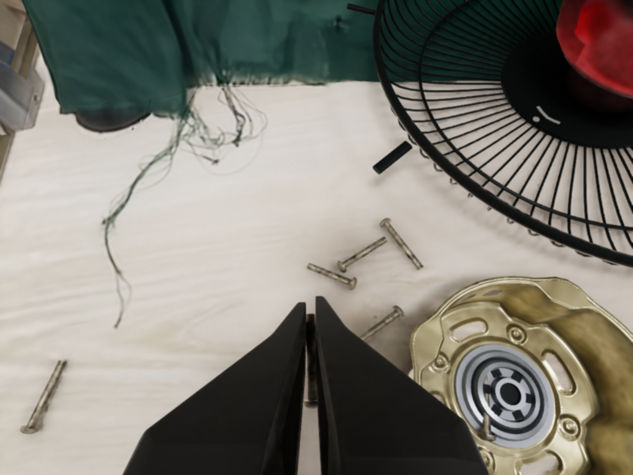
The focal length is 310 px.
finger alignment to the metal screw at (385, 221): right by 4 cm, up by 1 cm
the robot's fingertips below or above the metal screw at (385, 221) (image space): below
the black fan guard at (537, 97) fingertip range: 22 cm
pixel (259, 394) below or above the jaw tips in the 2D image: below
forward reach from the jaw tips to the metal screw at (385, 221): 7 cm
